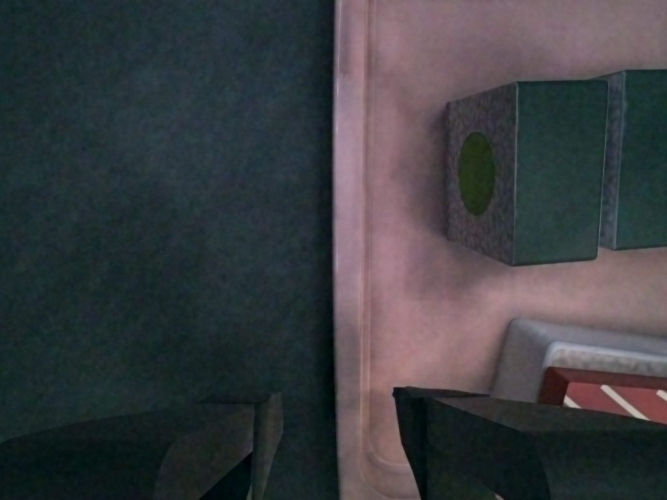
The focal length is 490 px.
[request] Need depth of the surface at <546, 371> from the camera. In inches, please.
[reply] 4.9 in
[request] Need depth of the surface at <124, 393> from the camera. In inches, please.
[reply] 5.4 in
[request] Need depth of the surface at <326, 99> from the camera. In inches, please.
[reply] 5.1 in
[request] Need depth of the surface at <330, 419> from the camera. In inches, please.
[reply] 5.8 in
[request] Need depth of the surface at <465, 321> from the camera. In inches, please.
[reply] 5.7 in
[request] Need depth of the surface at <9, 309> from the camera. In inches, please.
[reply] 5.0 in
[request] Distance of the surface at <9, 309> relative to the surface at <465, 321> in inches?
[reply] 4.9 in
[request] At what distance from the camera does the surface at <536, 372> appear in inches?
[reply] 5.1 in
